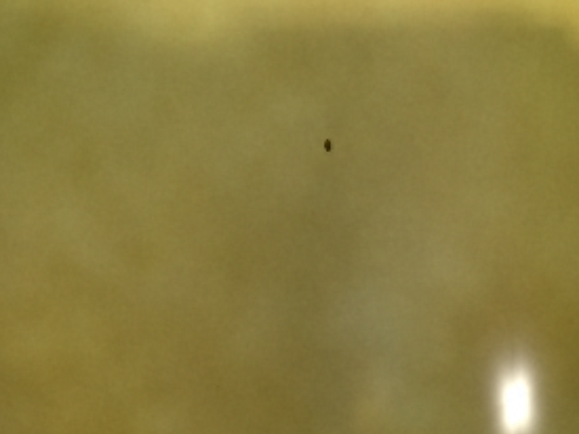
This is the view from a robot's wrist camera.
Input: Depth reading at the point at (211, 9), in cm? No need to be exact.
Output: 6 centimeters
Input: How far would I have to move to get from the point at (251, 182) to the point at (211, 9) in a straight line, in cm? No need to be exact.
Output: 1 centimeter
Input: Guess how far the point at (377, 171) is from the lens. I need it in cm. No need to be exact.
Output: 6 centimeters
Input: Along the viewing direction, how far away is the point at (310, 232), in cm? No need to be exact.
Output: 6 centimeters
